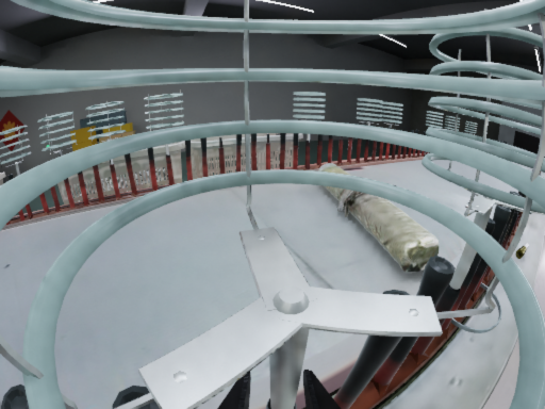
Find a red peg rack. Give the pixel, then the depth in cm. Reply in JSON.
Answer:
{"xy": [69, 191], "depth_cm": 51.9}

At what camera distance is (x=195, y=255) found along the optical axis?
0.389 m

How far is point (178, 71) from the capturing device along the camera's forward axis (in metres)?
0.067

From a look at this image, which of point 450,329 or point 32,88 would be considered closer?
point 32,88

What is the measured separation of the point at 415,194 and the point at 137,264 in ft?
1.331

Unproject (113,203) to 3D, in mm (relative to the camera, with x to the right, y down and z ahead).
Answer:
(-444, -1, 577)

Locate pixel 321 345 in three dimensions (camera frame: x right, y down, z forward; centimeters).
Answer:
(5.4, 15.3, 23.0)

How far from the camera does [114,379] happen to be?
6.56 inches

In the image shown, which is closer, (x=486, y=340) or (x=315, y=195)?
(x=486, y=340)

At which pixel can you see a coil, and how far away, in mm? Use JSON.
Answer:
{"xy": [502, 110], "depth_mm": 68}

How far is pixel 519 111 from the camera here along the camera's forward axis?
6.2 cm

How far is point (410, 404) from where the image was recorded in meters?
0.156

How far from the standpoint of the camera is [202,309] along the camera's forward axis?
27.9 centimetres

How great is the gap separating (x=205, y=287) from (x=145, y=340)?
0.117 meters

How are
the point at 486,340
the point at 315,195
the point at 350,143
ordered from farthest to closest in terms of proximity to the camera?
the point at 350,143
the point at 315,195
the point at 486,340

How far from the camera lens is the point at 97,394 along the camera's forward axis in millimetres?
144

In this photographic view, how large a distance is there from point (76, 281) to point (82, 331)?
12.0 cm

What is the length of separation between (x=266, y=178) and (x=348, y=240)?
0.374 meters

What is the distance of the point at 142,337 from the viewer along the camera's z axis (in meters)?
0.227
